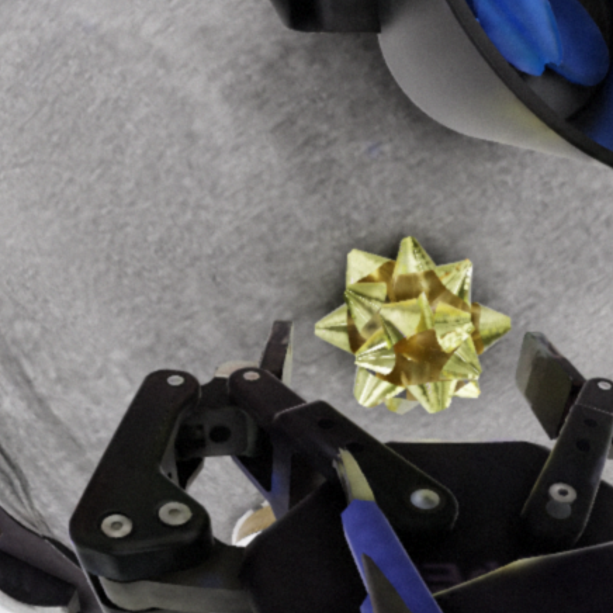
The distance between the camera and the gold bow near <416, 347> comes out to 16.9 cm.
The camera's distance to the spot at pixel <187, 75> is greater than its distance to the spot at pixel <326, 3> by 3.7 cm.
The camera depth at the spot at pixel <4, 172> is 16.5 cm.
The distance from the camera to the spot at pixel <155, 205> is 16.6 cm.
